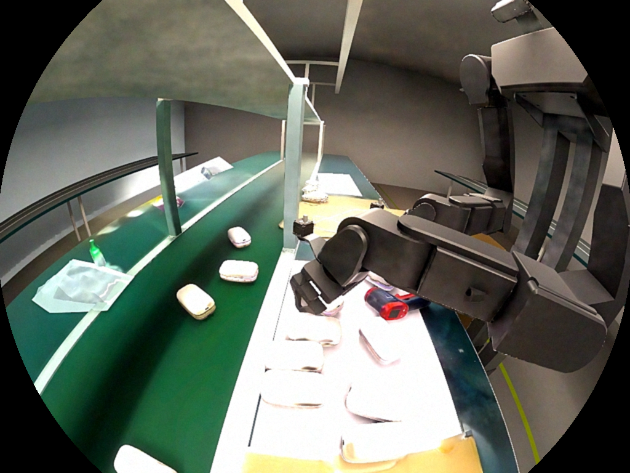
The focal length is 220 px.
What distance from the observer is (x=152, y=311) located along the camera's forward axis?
378 millimetres

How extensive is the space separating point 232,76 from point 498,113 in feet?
1.959

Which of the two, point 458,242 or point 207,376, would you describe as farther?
point 207,376

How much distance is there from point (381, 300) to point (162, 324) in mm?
465

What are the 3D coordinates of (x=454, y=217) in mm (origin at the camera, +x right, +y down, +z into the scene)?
(258, -36, 348)

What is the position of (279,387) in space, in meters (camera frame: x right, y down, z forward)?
(-0.049, 0.207, 0.249)

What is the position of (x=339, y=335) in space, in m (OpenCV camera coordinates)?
(0.043, 0.170, 0.350)

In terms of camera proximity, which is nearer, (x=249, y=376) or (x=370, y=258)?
(x=370, y=258)

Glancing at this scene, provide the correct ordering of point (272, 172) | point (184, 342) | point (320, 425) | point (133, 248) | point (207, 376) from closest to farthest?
point (320, 425) < point (207, 376) < point (184, 342) < point (133, 248) < point (272, 172)

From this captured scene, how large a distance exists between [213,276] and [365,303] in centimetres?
38.4

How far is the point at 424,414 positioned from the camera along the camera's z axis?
0.232m

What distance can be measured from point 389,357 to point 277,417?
201 mm

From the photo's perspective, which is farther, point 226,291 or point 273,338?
point 226,291

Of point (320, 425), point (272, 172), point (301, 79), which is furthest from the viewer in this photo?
point (272, 172)

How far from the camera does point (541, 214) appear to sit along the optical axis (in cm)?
28.7

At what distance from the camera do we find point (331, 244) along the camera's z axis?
10.67 inches

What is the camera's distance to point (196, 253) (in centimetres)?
60.5

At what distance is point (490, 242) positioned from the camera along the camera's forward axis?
999mm

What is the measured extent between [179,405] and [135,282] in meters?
0.379

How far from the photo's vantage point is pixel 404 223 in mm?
216

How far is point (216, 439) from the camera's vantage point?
0.620 feet

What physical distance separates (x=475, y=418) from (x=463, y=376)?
0.092m

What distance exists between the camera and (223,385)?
273 millimetres
